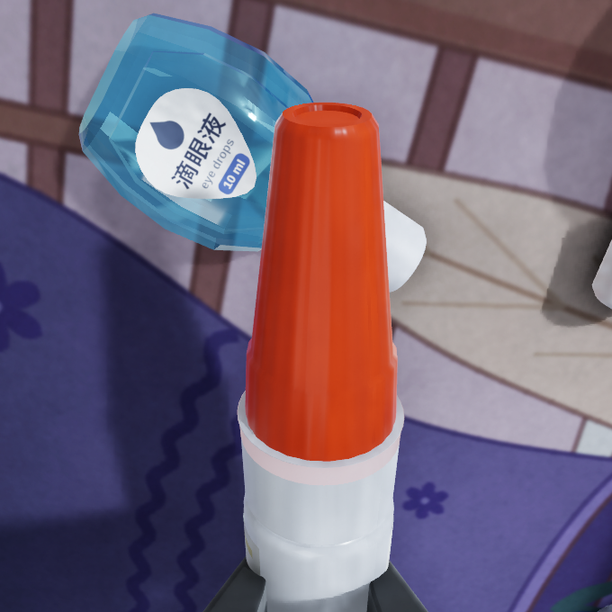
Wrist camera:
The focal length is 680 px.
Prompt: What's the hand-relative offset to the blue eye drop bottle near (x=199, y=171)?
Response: left 17 mm / up 62 mm / forward 13 mm

